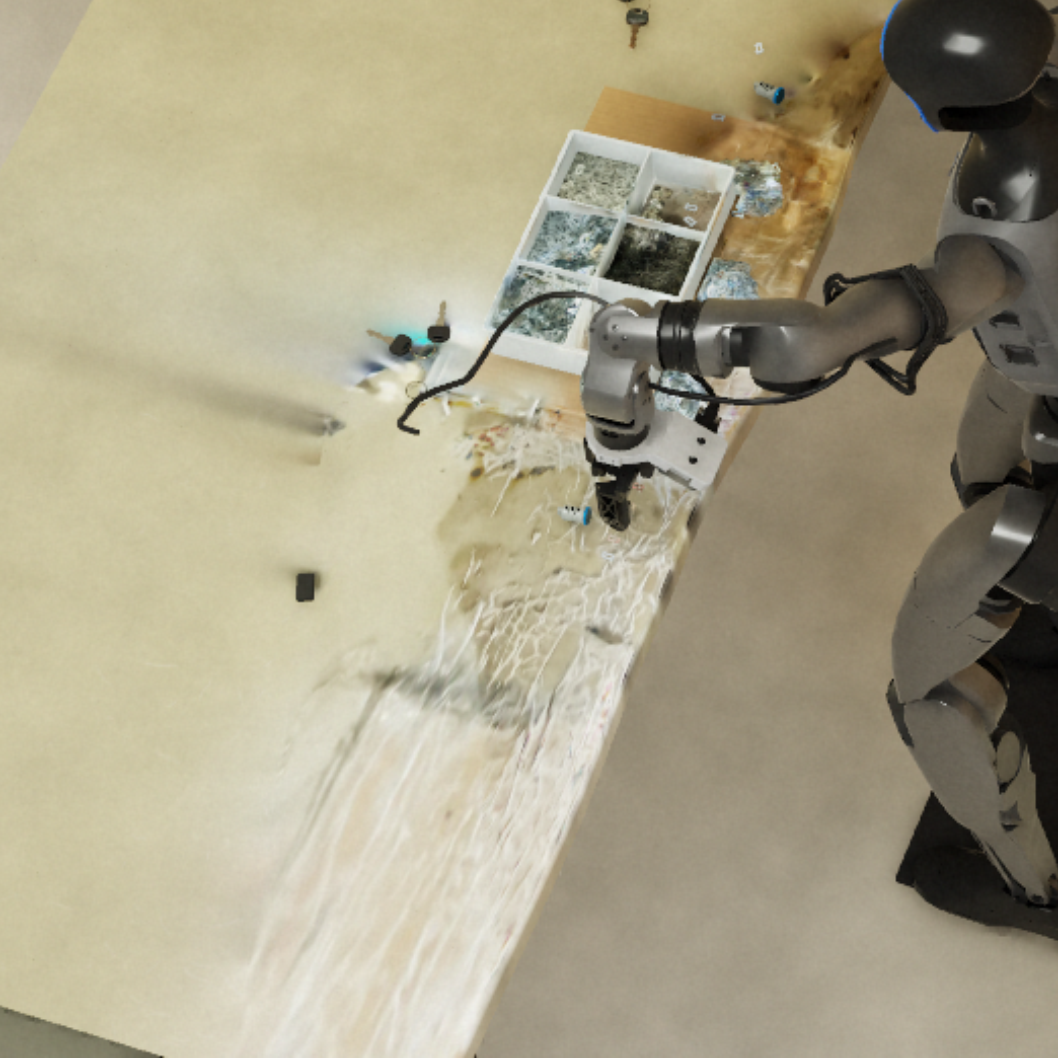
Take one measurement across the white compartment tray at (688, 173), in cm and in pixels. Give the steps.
Real size: about 16.7 cm
Edge pixels: (531, 219), (696, 289)
Size in the image = sqrt((696 - 531)^2 + (289 - 219)^2) = 179 px
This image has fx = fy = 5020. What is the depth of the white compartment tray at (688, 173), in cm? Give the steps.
Distance = focal length * real size / size in the image = 5020 * 16.7 / 179 = 468.3 cm
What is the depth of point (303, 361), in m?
4.557
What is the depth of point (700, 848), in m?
5.190
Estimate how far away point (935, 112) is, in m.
4.227
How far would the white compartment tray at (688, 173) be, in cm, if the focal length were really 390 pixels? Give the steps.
Distance = focal length * real size / size in the image = 390 * 16.7 / 179 = 36.4 cm
